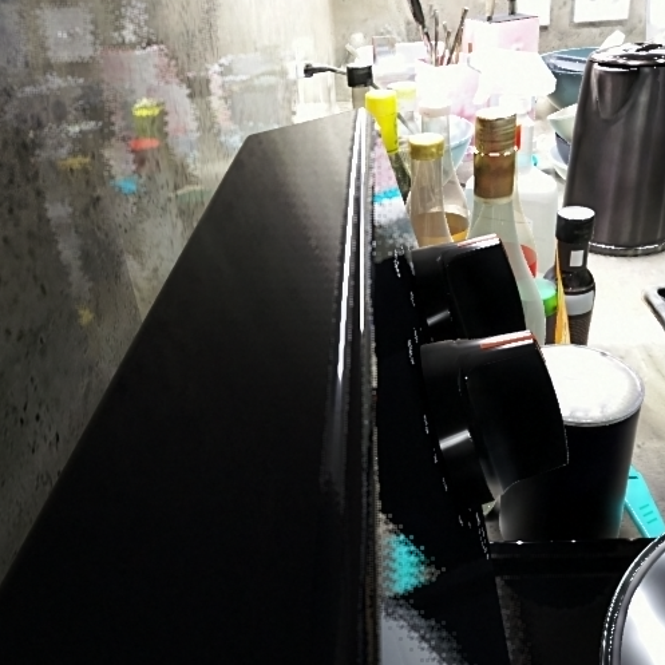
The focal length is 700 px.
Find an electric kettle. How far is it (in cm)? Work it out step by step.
Position in the image: (633, 105)
Opposite edges: (615, 246), (644, 43)
Span in the image = sqrt((644 - 615)^2 + (246 - 43)^2) = 205 px
True span: about 24.2 cm
Distance from the camera = focal length * true span / span in the image = 700 * 24.2 / 205 = 82.6 cm
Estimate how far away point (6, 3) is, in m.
0.219
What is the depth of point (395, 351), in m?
0.182
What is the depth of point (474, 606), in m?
0.185
